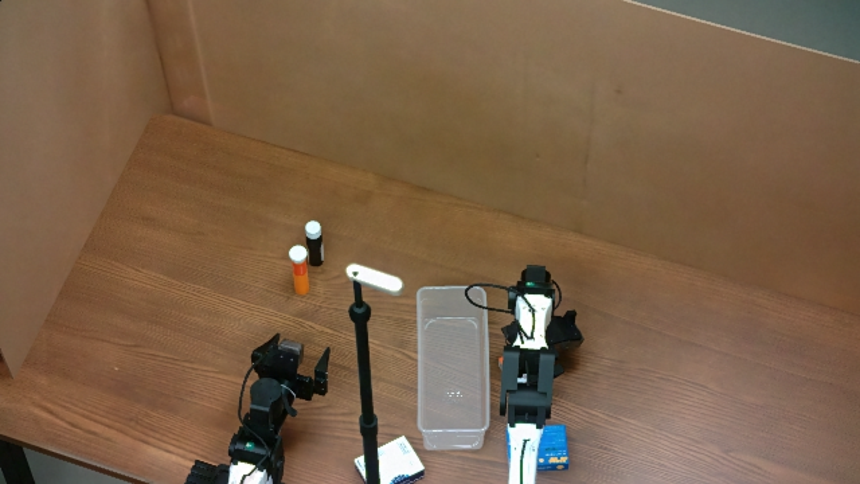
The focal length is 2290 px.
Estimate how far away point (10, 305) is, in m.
4.328
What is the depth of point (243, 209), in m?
4.641
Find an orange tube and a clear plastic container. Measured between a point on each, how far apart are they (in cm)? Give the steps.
Orange tube: at (304, 287), depth ≈ 450.8 cm
Clear plastic container: at (449, 335), depth ≈ 447.4 cm
Offset in the image plane ≈ 30.0 cm
Depth offset = 450.8 - 447.4 = 3.4 cm
Straight-line distance = √(offset in the image plane² + depth offset²) = √(30.0² + 3.4²) = 30.2 cm
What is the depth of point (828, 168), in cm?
412.9
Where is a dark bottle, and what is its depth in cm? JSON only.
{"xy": [315, 248], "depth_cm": 450.8}
